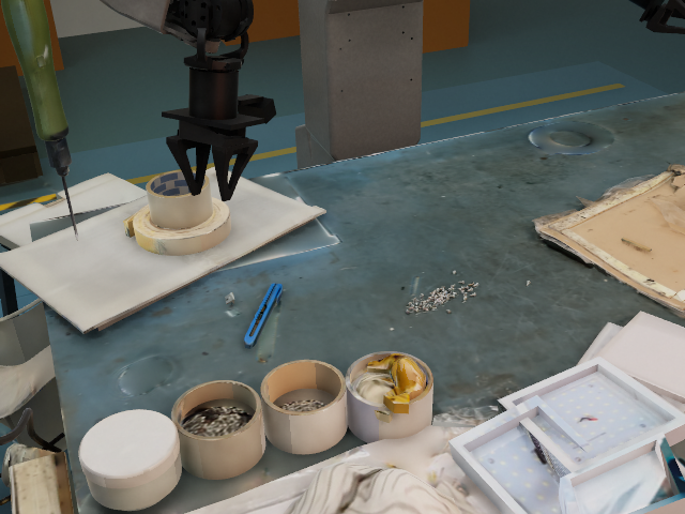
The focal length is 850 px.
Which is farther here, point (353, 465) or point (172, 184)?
point (172, 184)

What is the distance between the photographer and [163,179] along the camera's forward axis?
118.3cm

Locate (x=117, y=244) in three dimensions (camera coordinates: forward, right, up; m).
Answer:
(1.162, -0.309, 0.017)

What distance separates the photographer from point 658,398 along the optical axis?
31.18 inches

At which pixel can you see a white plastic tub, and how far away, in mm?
(161,483), 765 mm

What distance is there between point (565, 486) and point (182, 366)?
454 millimetres

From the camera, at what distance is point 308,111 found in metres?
1.634

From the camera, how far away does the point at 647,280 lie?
107.0cm

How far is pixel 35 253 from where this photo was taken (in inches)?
45.11

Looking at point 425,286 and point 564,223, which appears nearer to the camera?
point 425,286

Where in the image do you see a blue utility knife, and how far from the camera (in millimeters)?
[274,297], 1056 millimeters

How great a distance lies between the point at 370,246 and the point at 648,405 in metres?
0.475

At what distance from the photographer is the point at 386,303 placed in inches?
41.49

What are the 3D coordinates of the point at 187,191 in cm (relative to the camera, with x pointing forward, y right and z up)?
(120.4, -22.0, 9.4)

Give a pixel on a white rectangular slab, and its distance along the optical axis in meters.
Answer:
[88,269], 1.110 meters

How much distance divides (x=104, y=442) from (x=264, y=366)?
0.739 feet

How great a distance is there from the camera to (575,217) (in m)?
1.195

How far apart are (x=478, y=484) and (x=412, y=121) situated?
94.4cm

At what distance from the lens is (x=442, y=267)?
1.122 meters

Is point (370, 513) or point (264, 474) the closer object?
point (370, 513)
